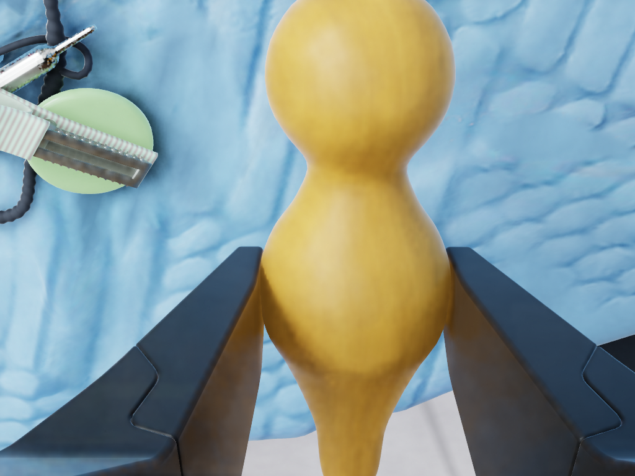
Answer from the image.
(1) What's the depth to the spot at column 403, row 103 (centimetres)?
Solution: 8.8 centimetres.
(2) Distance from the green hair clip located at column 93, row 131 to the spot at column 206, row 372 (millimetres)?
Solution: 78 millimetres.
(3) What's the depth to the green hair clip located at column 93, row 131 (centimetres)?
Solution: 14.2 centimetres.
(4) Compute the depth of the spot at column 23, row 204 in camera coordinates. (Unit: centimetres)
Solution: 15.5 centimetres.
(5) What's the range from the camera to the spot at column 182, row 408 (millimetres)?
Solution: 74 millimetres.
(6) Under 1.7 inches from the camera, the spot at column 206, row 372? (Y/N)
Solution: N.
